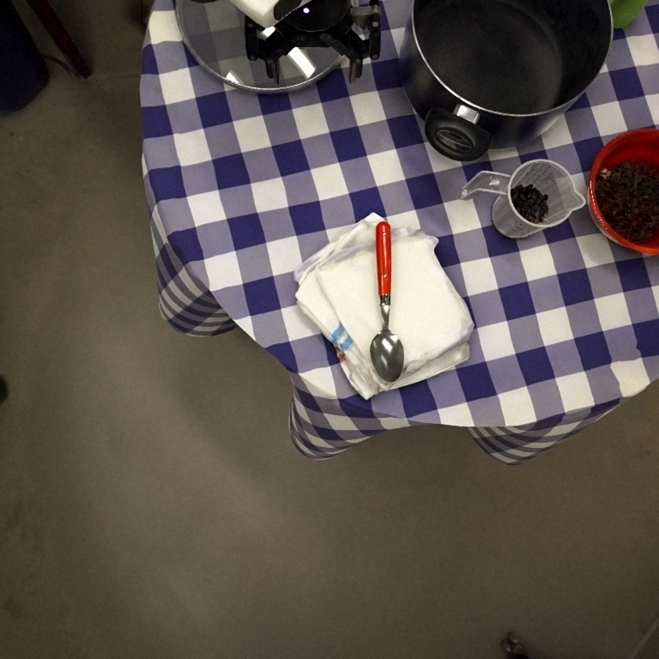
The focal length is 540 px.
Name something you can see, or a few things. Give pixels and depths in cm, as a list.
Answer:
- red bowl [637,148]: 71.5 cm
- red-handled spoon [383,359]: 64.1 cm
- clear plastic cup [546,180]: 68.2 cm

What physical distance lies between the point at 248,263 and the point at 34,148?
1.092 m

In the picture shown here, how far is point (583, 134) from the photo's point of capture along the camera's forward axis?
0.746 metres

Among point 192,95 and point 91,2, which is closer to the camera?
point 192,95

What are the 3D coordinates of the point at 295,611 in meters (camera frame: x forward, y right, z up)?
(1.356, -0.085, -0.710)

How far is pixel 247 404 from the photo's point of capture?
1.406 m

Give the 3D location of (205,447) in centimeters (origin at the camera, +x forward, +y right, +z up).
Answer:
(138.8, -32.0, -30.4)

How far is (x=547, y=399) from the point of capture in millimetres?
703

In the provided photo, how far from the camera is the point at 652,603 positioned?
1.407 metres

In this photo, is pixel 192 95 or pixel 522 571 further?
pixel 522 571

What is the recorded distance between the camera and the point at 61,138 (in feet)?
4.779

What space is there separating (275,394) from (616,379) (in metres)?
0.880

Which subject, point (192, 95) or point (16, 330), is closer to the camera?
point (192, 95)

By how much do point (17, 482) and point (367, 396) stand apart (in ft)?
3.657

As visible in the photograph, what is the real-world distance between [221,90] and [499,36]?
1.292ft

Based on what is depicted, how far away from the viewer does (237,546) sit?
1366 millimetres

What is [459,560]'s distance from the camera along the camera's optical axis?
1.392m

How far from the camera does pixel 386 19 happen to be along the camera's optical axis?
75.0 cm
